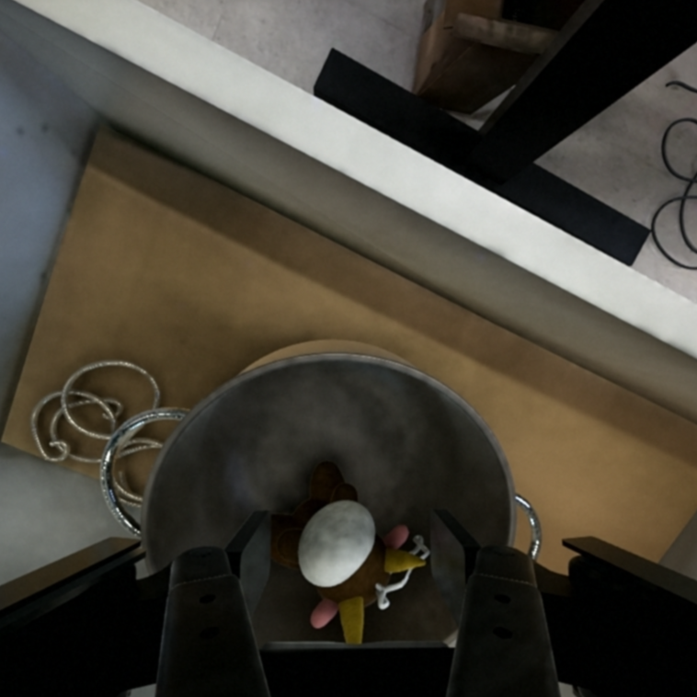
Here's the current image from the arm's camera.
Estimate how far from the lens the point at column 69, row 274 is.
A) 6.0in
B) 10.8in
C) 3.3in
A) 6.0in
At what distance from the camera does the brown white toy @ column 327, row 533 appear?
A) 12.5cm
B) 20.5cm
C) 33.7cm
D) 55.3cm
A) 12.5cm
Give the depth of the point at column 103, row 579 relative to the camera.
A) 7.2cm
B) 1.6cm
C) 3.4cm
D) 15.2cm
A) 7.2cm
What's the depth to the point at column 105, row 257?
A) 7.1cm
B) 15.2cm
B) 15.2cm
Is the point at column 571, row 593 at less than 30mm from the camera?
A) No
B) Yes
A) No
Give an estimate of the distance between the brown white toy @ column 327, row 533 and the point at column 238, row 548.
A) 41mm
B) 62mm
A) 41mm
